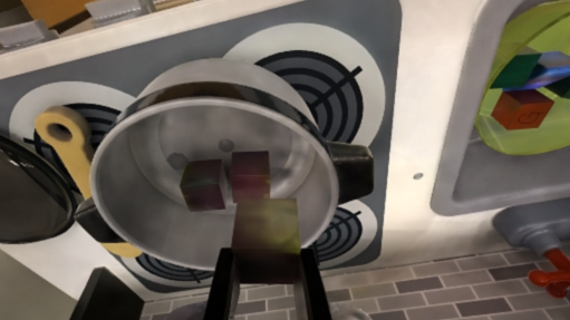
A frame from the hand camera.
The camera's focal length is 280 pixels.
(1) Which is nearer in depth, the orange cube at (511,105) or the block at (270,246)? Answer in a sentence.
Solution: Looking at the orange cube at (511,105) and the block at (270,246), what sits nearer the lens is the block.
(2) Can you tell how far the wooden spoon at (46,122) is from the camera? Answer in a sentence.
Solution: The wooden spoon at (46,122) has a depth from the camera of 0.157 m.
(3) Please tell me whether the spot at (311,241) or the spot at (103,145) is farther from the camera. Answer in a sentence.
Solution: Of the pair the spot at (311,241) and the spot at (103,145), the one farther out is the spot at (311,241).
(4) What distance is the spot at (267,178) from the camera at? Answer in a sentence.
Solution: The range from the camera to the spot at (267,178) is 0.177 m.
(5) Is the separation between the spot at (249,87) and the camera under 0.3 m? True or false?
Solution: true
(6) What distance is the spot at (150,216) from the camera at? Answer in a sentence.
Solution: The spot at (150,216) is at a depth of 0.175 m.
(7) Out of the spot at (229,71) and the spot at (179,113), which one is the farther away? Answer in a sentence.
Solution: Of the spot at (229,71) and the spot at (179,113), the one farther from the camera is the spot at (179,113).
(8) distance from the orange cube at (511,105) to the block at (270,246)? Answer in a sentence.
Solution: Taking depth into account, the orange cube at (511,105) and the block at (270,246) are 0.261 m apart.
